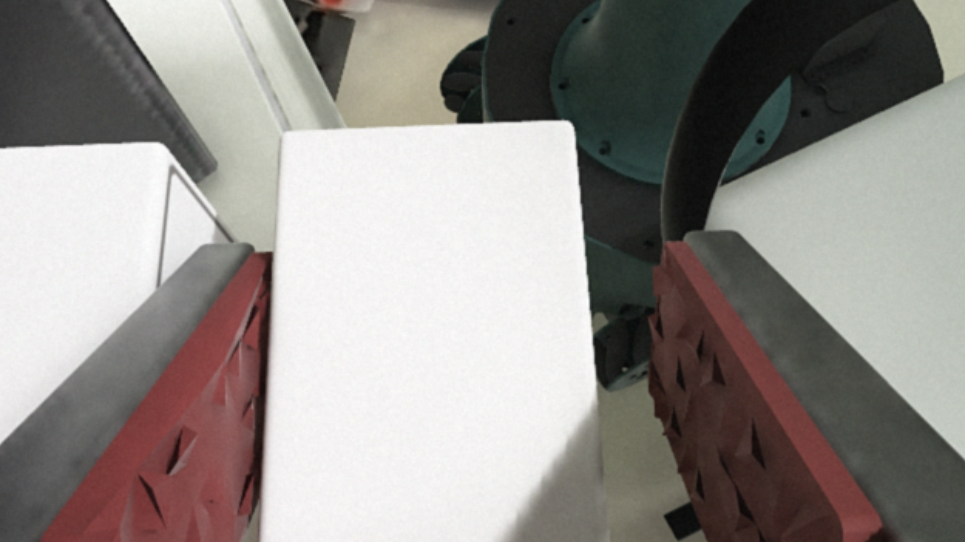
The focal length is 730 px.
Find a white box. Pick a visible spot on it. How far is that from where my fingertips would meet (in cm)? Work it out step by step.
Where the fingertips would meet: pixel (471, 321), depth ≈ 7.4 cm
White box: pixel (400, 278), depth ≈ 6.4 cm
Forward = object depth - fingertip depth = 6.4 - 7.4 = -1.0 cm
Right of the fingertips ≈ -0.6 cm
Down from the fingertips ≈ -0.3 cm
Total distance = √(forward² + right² + down²) = √((-1.0)² + (-0.6)² + (-0.3)²) = 1.2 cm
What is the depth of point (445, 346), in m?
0.062
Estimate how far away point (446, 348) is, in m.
0.062
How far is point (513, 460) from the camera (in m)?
0.059
